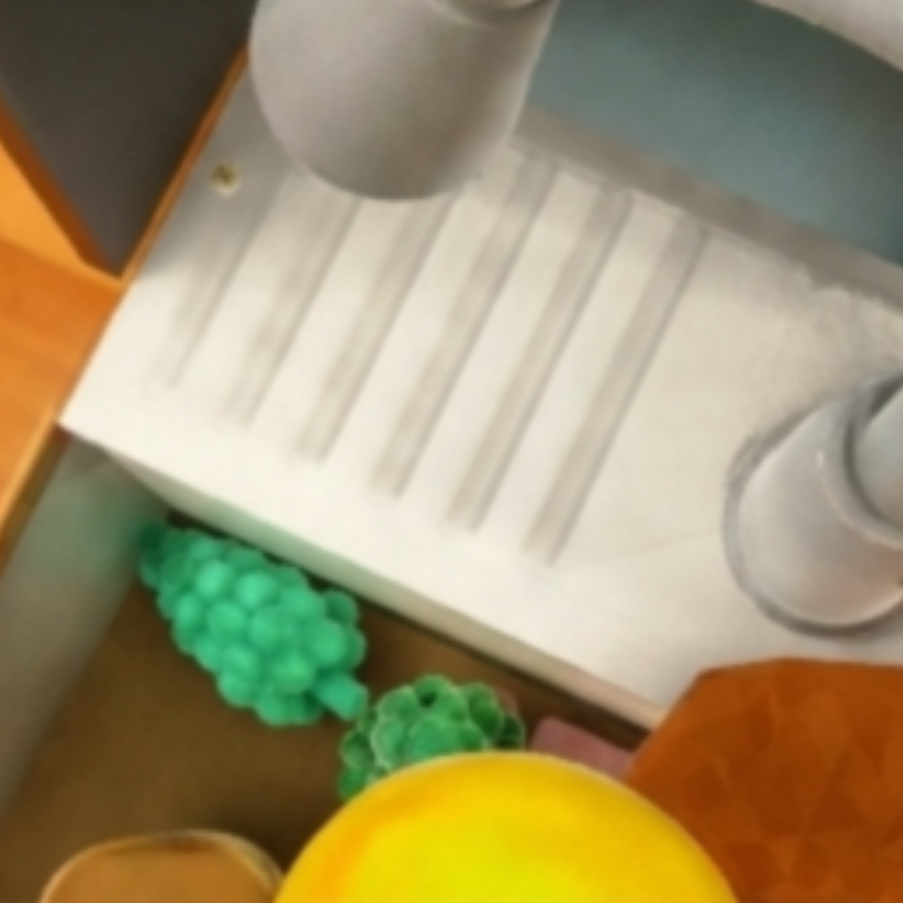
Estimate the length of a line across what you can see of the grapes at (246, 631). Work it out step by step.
Actual size ≈ 3.6 cm
Endpoints: (219, 688), (279, 567)
Size in pixels = √((279 - 219)² + (688 - 567)²) = 135 px
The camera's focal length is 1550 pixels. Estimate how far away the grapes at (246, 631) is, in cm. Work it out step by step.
Distance = focal length · actual size / size in pixels = 1550 · 3.6 / 135 = 41.3 cm
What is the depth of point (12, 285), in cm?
34.3
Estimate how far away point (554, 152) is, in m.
0.35
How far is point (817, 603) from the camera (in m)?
0.31
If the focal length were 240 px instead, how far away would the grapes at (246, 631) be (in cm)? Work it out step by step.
Distance = focal length · actual size / size in pixels = 240 · 3.6 / 135 = 6.4 cm
